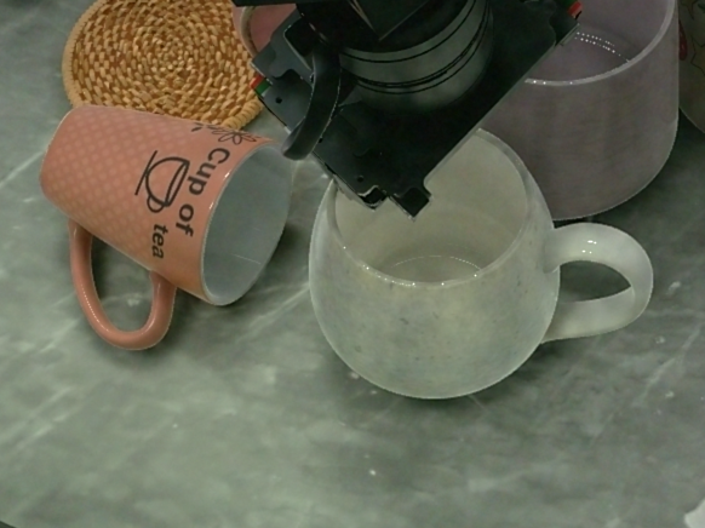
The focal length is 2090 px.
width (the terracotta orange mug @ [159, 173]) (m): 0.086
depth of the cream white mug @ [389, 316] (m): 0.769
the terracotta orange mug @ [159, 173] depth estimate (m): 0.826
